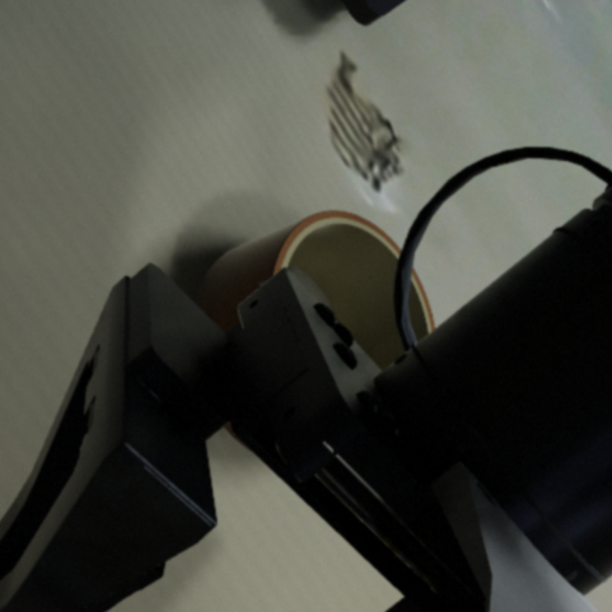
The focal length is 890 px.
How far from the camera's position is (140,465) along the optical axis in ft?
0.423

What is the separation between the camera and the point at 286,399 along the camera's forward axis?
14.7 centimetres

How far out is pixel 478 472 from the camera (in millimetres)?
155

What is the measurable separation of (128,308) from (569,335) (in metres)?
0.081

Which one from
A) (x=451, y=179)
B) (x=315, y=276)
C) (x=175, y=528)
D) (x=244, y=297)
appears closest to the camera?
(x=175, y=528)

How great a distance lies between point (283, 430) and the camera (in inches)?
5.52

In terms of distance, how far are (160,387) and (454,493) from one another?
5.0 centimetres

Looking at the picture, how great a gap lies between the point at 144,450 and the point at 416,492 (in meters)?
0.043

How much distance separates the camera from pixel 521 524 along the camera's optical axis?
0.154m

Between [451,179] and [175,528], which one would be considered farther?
[451,179]

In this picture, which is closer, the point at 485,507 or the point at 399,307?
the point at 485,507

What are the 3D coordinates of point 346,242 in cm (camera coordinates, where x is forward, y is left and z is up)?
(34.3, -1.5, 2.4)

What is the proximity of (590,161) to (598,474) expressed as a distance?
0.265 feet

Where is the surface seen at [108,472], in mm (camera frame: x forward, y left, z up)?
(129, 28, -24)

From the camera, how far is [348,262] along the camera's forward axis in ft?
1.163

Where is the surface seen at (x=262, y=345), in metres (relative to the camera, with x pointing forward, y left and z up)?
(0.166, 0.008, -0.007)

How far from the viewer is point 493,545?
5.22 inches

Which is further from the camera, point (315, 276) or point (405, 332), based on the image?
point (315, 276)

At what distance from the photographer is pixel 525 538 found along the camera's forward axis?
0.500 ft

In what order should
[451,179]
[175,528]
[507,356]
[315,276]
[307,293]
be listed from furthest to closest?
[315,276], [451,179], [307,293], [507,356], [175,528]

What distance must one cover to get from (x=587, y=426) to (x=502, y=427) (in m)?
0.014

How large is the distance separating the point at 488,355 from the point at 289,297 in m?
0.039

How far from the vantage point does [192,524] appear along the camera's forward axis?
134 millimetres
